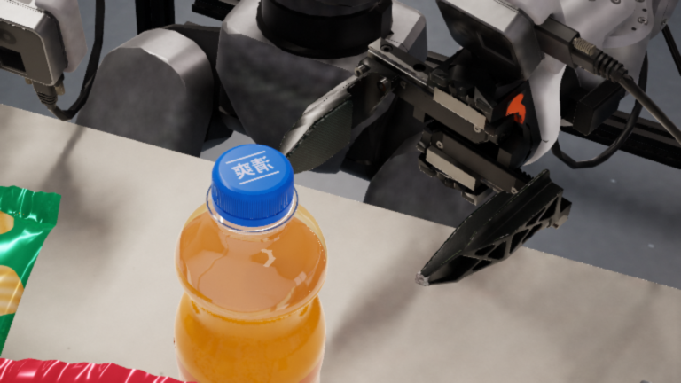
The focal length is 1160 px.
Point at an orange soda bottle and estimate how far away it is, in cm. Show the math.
Location: (254, 308)
Endpoints: (180, 284), (323, 284)
Size in the image = 323 - 180 = 143 px
Physical size ~ 5.2 cm
Distance = focal length * physical size / size in the image = 1160 * 5.2 / 143 = 42.2 cm
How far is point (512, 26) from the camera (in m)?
0.468
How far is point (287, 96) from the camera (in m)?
0.795
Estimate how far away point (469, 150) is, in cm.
52.8
